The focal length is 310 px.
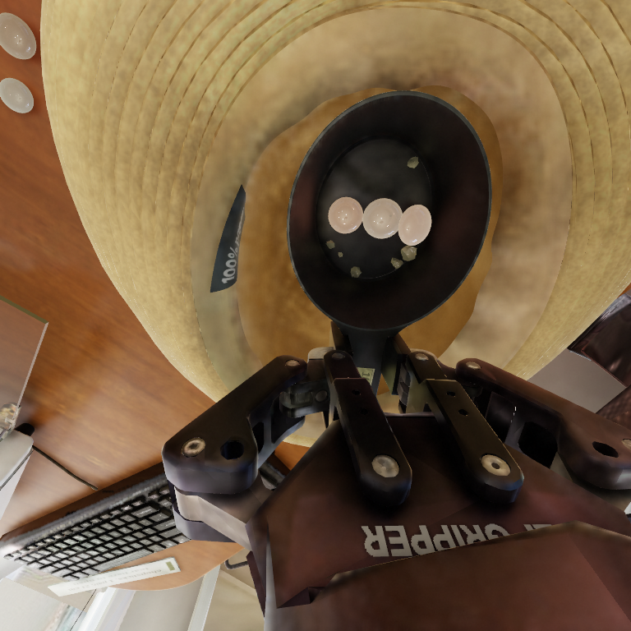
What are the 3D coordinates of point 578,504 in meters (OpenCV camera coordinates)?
(0.059, 0.042, 0.070)

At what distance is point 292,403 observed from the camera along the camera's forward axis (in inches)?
4.72

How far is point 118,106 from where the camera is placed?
0.100m

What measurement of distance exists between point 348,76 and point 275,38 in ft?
0.100

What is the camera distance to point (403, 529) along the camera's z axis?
6.2cm

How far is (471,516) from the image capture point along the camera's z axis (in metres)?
0.066

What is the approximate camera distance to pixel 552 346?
17.9 cm

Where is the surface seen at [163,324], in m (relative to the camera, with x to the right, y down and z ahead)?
(-0.074, 0.005, 0.151)

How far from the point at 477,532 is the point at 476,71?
14.7cm

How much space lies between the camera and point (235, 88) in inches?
4.21

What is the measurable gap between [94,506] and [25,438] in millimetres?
124

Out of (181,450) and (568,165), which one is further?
(568,165)

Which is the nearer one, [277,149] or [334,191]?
[334,191]

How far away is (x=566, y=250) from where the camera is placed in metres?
0.142

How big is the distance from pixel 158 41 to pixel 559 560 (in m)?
0.141

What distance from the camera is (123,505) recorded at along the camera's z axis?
0.371m

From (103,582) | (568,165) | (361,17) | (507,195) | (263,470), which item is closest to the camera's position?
(361,17)
